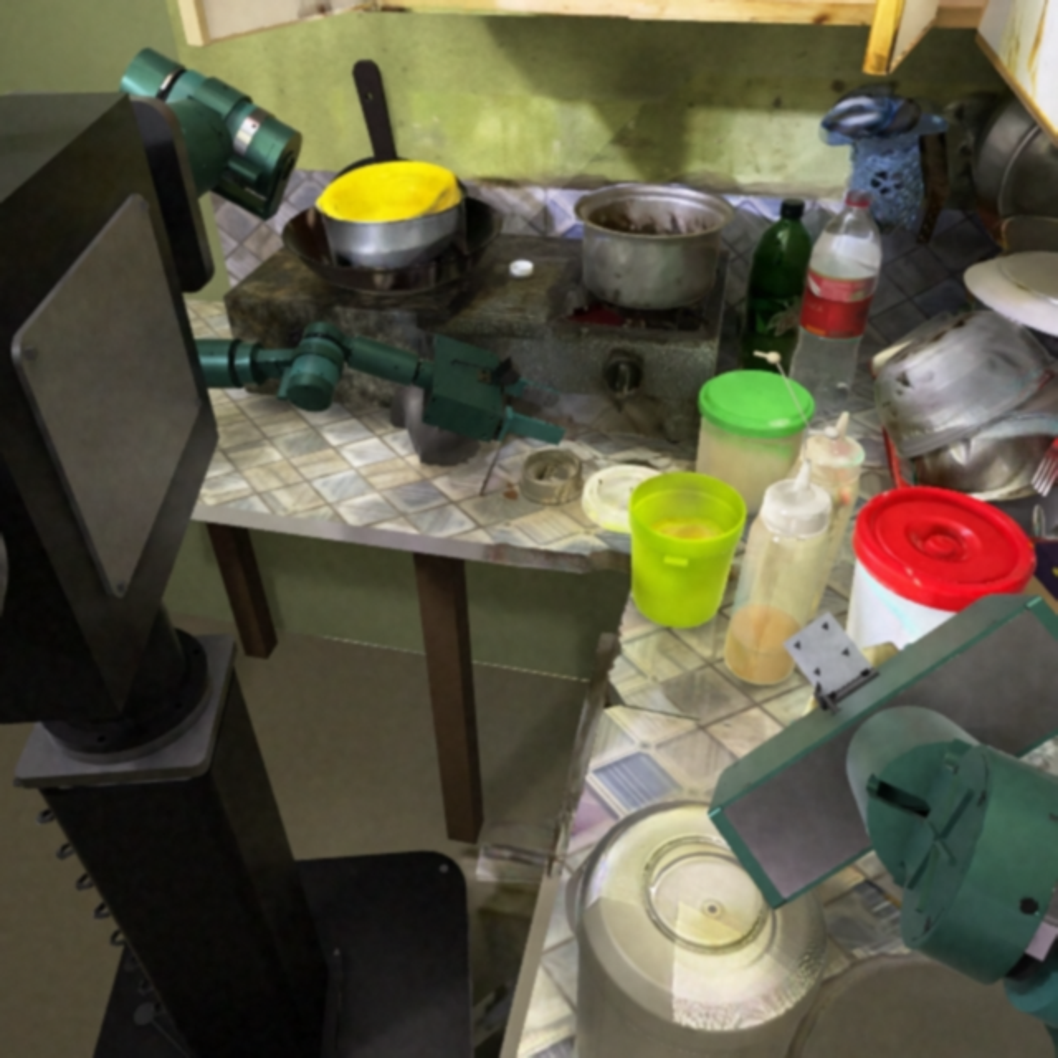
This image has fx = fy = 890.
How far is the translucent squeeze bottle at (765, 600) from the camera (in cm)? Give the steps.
Real span ≈ 7.2 cm
Edge pixels: (735, 594), (809, 610)
Span in the image = √((809 - 735)² + (610 - 594)²) = 76 px
Depth = focal length · real span / span in the image = 890 · 7.2 / 76 = 84.3 cm
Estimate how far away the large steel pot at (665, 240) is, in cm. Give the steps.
Real span ≈ 17.8 cm
Edge pixels: (583, 245), (719, 245)
Span in the image = 719 - 583 = 136 px
Depth = focal length · real span / span in the image = 890 · 17.8 / 136 = 116.5 cm
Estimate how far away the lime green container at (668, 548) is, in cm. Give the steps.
Real span ≈ 17.1 cm
Edge pixels: (687, 472), (687, 627)
Span in the image = 627 - 472 = 155 px
Depth = focal length · real span / span in the image = 890 · 17.1 / 155 = 98.2 cm
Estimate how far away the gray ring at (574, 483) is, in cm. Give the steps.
Real span ≈ 7.9 cm
Edge pixels: (521, 477), (581, 477)
Span in the image = 581 - 521 = 60 px
Depth = focal length · real span / span in the image = 890 · 7.9 / 60 = 117.2 cm
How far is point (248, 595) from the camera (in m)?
2.034
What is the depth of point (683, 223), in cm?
128.0
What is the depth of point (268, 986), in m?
0.949
